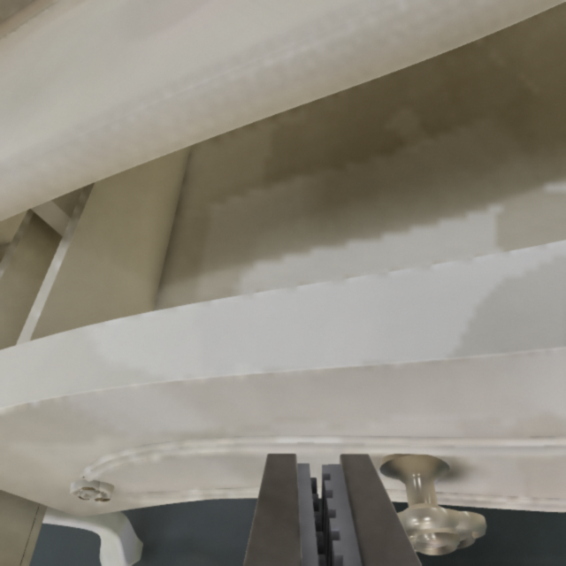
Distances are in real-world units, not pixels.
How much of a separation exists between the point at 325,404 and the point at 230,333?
3.4 cm

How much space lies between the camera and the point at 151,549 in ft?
3.009

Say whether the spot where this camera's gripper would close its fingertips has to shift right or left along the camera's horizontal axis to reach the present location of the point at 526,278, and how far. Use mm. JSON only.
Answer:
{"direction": "right", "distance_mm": 50}

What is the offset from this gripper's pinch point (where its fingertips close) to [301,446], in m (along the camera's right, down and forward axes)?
(0.000, 0.016, 0.088)

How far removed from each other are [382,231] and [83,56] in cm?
21.1

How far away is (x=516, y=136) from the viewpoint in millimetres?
290

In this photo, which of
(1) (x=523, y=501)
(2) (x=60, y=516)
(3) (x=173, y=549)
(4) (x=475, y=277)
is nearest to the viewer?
(4) (x=475, y=277)

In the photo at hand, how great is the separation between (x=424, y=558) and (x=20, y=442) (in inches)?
27.48

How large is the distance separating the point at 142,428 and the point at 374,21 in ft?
0.538

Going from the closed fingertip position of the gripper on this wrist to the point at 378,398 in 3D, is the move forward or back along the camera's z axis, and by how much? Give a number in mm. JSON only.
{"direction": "forward", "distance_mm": 52}

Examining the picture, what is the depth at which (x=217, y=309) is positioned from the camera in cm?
15.1

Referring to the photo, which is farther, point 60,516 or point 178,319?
point 60,516

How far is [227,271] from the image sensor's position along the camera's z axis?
33.5 centimetres

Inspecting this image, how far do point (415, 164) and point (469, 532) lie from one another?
8.99 inches

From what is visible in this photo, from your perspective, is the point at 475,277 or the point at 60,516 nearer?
the point at 475,277

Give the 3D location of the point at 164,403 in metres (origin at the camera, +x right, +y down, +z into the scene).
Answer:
(-0.038, 0.039, 0.155)

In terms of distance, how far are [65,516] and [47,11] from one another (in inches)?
27.72

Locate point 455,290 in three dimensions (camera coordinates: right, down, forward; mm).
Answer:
(42, 2, 117)

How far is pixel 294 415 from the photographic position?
14.8 centimetres

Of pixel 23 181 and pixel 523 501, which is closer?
pixel 523 501

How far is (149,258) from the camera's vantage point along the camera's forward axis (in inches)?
14.07

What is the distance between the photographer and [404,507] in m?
0.767

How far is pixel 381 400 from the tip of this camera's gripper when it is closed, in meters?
0.057

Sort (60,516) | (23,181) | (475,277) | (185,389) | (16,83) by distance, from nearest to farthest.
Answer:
1. (475,277)
2. (185,389)
3. (23,181)
4. (16,83)
5. (60,516)

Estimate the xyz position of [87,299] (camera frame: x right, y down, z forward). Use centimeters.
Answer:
(-11.7, 1.0, 28.8)

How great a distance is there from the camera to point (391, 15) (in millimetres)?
161

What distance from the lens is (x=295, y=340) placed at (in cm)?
12.9
